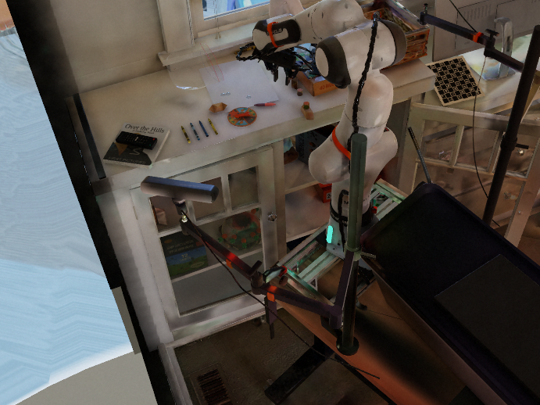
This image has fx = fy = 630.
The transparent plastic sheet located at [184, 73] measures 0.2 metres across.
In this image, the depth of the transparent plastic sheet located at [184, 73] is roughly 2.2 metres.
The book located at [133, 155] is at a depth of 2.0 metres.
